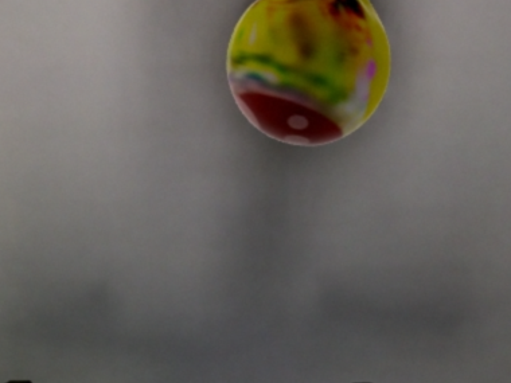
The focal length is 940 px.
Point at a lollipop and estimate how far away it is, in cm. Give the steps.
Position in the image: (299, 34)
Edges: (241, 17), (377, 17)
Size in pixels = 377 − 241 = 136 px
Physical size ≈ 2.1 cm
Depth = focal length × physical size / size in pixels = 940 × 2.1 / 136 = 14.5 cm
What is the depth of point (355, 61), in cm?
13.9
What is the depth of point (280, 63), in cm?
13.9
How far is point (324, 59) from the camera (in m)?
0.138
